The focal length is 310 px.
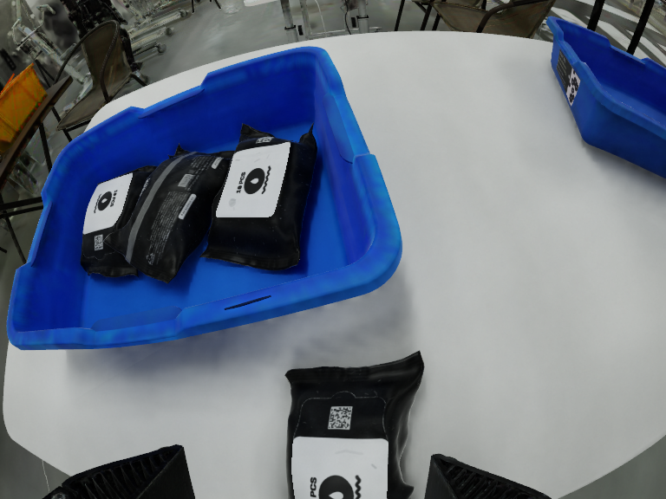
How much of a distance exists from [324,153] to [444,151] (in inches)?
4.41

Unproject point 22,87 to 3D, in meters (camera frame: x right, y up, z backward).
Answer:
(-1.085, 0.566, -0.572)

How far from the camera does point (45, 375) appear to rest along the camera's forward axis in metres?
0.207

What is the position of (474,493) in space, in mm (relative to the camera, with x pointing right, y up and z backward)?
(40, -68, -60)

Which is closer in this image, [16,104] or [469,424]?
[469,424]

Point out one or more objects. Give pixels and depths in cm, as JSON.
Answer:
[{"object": "black packet", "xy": [260, 219], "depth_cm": 21.9}, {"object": "side table", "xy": [11, 154], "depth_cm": 54.4}, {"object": "orange bin", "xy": [22, 106], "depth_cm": 59.4}, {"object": "blue bin", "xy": [599, 87], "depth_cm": 18.8}]

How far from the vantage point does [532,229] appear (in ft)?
0.722

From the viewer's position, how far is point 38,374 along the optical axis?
0.208 meters

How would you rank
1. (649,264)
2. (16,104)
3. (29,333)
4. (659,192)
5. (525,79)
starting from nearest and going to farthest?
(29,333), (649,264), (659,192), (525,79), (16,104)

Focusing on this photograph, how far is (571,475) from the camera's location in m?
0.129

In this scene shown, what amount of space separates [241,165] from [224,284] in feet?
0.319

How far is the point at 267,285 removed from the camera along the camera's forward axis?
0.734 feet

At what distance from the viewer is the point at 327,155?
0.828ft

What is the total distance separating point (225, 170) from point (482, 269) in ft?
0.758

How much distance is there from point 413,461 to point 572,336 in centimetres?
14.8

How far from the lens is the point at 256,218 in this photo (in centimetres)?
22.0

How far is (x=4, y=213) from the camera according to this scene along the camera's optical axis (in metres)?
0.895

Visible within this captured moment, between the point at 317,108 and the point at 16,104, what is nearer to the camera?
the point at 317,108
